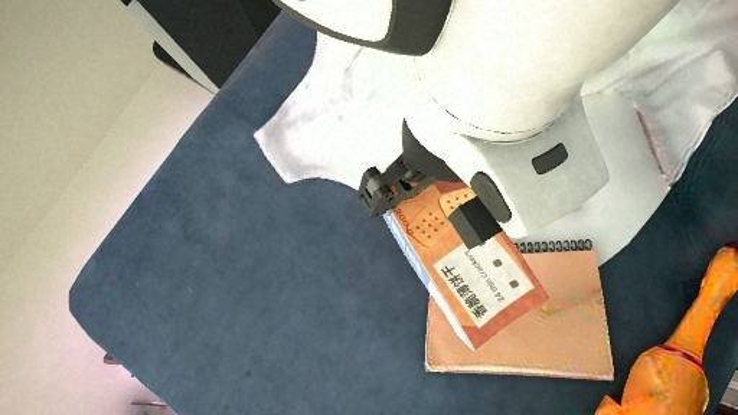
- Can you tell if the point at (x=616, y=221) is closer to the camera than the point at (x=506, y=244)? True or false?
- False.
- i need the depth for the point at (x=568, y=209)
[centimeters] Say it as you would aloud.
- Twenty centimetres.
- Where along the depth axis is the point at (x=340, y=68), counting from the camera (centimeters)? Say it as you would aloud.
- Fifty-one centimetres.
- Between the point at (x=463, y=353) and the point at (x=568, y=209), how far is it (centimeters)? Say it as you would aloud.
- Twenty-eight centimetres.
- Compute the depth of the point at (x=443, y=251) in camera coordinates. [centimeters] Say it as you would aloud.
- Thirty-seven centimetres.
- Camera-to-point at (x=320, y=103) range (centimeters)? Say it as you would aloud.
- Fifty centimetres.
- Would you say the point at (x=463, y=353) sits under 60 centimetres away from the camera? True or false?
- True.
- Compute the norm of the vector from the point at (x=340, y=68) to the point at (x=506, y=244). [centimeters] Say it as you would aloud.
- Thirty-one centimetres.
